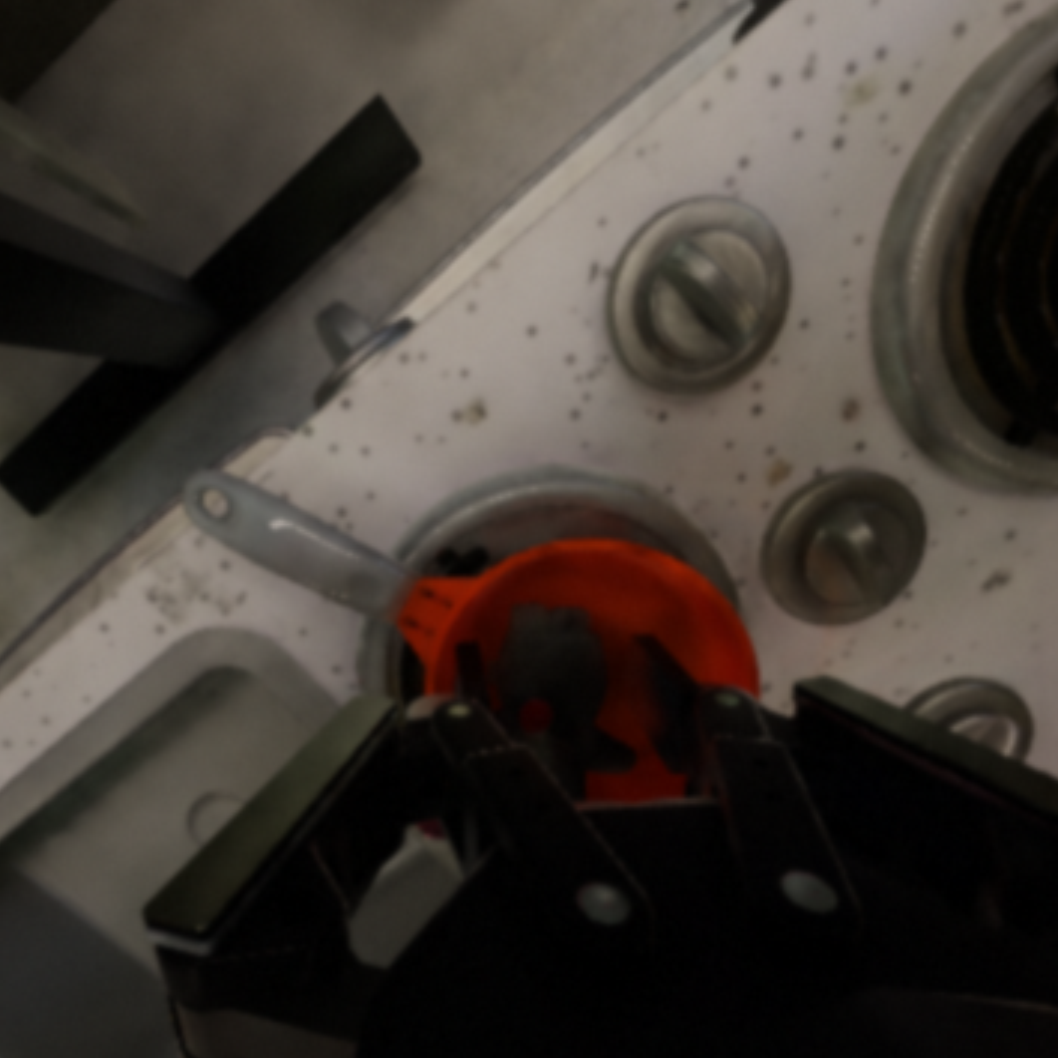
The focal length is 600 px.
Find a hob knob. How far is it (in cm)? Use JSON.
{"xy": [847, 536], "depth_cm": 18.4}
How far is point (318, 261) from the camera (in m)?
0.664
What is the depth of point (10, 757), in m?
0.225
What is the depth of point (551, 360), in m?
0.184
